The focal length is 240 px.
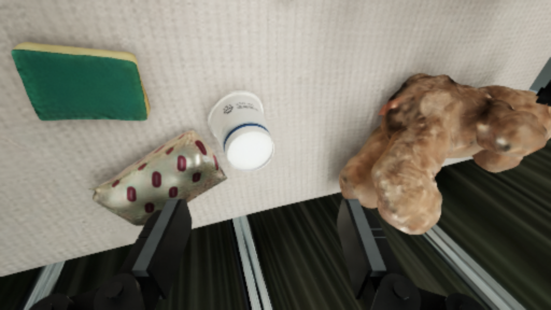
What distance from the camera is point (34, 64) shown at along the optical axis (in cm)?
20.9

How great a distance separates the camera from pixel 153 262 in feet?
0.28

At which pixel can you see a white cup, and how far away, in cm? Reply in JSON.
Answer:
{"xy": [242, 121], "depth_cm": 25.8}

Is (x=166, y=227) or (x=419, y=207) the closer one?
(x=166, y=227)

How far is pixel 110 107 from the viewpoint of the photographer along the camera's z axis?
0.25 meters

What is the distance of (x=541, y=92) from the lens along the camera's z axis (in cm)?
13.2

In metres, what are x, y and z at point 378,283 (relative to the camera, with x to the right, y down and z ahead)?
(0.036, 0.045, 0.083)

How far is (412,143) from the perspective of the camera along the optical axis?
0.32 metres

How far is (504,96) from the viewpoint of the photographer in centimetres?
36.4

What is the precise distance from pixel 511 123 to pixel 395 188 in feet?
0.49

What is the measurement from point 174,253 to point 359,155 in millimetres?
364

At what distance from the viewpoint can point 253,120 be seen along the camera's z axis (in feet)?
0.86

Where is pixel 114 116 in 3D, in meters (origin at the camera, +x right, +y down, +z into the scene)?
(-0.172, -0.041, 0.254)

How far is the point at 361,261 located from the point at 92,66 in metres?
0.28

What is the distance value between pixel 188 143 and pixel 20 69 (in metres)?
0.16

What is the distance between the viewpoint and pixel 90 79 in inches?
8.99

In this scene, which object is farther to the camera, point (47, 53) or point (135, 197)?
point (135, 197)

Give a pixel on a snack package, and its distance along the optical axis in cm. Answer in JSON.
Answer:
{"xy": [195, 166], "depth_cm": 29.4}

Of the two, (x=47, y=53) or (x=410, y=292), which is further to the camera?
(x=47, y=53)
